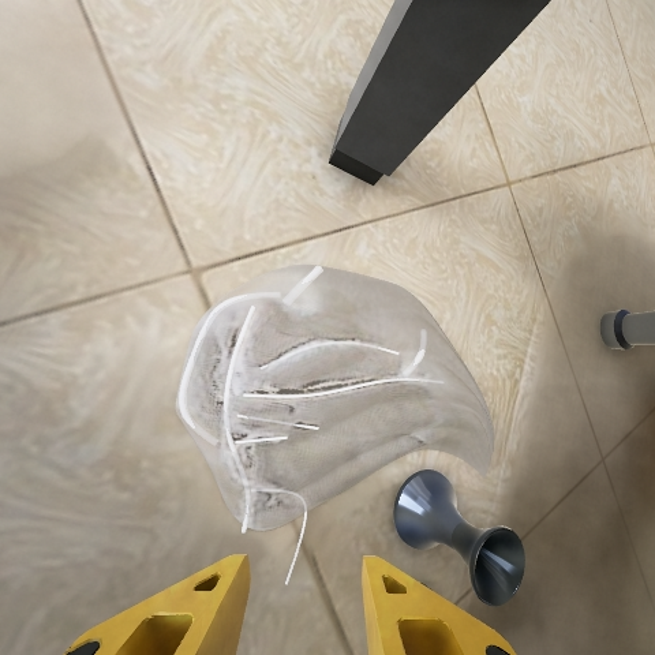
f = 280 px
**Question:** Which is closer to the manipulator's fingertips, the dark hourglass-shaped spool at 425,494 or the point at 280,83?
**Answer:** dark hourglass-shaped spool

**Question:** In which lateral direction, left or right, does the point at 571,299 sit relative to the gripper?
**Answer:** right

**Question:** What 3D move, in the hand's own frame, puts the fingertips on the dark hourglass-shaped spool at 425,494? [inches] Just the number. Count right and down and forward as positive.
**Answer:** (2.8, 2.8, 3.7)

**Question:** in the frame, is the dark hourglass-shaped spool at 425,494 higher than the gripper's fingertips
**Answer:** yes

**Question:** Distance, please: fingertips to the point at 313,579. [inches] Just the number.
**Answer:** 4.9

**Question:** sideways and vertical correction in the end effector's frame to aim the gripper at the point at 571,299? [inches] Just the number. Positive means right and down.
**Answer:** (9.8, -1.7)

